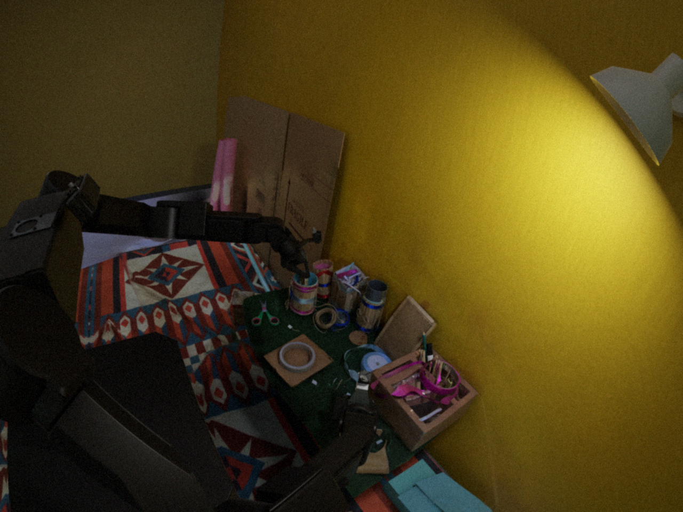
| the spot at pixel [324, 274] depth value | 1038 millimeters |
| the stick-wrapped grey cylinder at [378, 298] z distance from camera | 927 millimeters |
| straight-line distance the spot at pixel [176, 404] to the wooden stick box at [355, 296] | 617 millimeters |
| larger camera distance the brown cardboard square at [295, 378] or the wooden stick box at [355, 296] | The wooden stick box |
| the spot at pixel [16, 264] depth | 252 millimeters |
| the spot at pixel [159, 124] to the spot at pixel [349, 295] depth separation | 1048 millimeters |
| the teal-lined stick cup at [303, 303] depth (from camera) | 979 millimeters |
